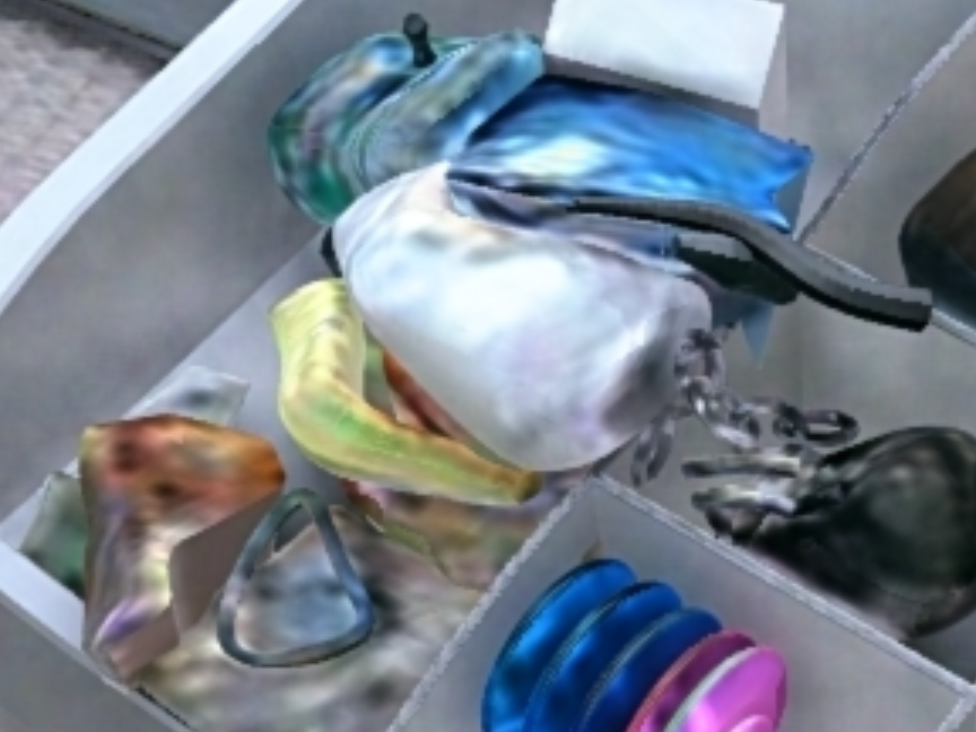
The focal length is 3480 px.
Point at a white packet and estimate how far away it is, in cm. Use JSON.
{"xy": [465, 337], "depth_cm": 42.4}
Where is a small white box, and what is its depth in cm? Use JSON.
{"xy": [662, 52], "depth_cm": 45.9}
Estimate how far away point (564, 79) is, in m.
0.462
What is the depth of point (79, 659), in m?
0.436
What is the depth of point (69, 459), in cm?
48.7
